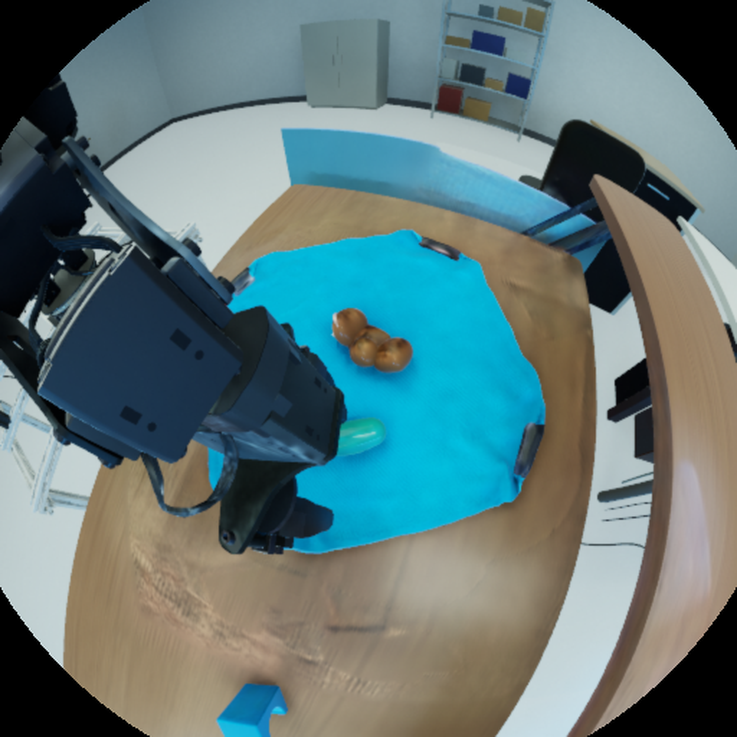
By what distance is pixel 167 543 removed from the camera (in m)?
0.177

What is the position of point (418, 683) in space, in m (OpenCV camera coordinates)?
(0.038, 0.242, 0.132)

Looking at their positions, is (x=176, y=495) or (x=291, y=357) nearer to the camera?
(x=291, y=357)

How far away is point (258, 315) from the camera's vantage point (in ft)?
0.237

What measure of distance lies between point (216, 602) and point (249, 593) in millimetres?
33

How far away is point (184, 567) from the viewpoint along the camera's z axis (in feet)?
0.557

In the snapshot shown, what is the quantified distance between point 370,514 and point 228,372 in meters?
0.177

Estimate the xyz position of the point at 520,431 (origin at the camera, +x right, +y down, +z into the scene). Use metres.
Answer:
(0.127, 0.052, 0.220)

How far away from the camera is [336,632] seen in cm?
15.5

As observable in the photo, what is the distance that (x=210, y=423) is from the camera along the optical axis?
6.4cm

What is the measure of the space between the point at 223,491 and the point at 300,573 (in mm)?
153

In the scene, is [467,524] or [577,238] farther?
[577,238]

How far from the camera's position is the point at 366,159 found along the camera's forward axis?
380 mm

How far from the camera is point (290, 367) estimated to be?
78 mm

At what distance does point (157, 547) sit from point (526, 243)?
0.530m

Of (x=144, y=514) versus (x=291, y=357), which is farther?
(x=144, y=514)

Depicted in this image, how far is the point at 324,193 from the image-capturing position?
37.3 centimetres
